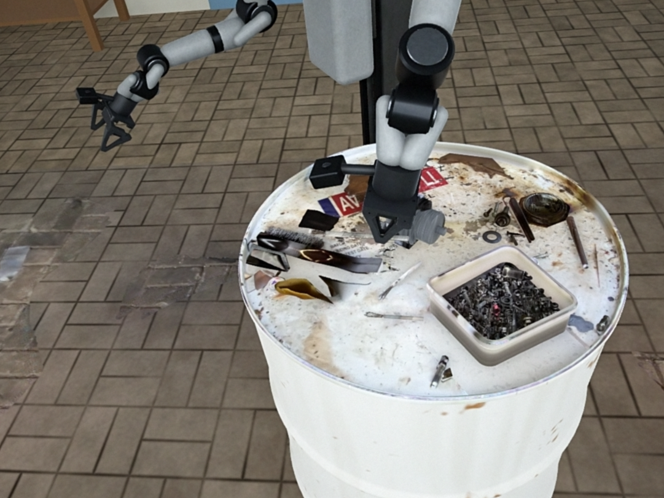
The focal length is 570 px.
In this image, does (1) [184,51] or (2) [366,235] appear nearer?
(2) [366,235]

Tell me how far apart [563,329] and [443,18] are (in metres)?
0.425

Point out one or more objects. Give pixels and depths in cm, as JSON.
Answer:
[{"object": "brown scrap", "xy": [473, 162], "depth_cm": 106.7}, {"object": "plastic tub", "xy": [506, 350], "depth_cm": 72.4}, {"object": "large brush", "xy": [294, 247], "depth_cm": 91.0}]

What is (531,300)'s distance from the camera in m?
0.777

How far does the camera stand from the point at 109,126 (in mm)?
1348

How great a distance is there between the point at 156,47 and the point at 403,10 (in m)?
0.586

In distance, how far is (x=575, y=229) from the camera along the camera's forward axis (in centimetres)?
89.9

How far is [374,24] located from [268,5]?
0.298 metres

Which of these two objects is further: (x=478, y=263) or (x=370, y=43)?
(x=370, y=43)

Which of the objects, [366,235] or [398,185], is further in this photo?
[366,235]

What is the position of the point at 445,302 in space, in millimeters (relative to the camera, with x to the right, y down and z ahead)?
(149, 70, 750)

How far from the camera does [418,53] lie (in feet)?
2.100

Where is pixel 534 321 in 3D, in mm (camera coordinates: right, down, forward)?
(266, 96, 759)

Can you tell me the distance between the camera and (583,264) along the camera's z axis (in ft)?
2.784

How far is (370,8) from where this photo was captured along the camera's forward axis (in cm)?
117.7

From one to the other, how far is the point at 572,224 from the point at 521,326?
24.0 cm

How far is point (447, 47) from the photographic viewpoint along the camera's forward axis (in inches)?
25.22

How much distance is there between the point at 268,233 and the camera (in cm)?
94.1
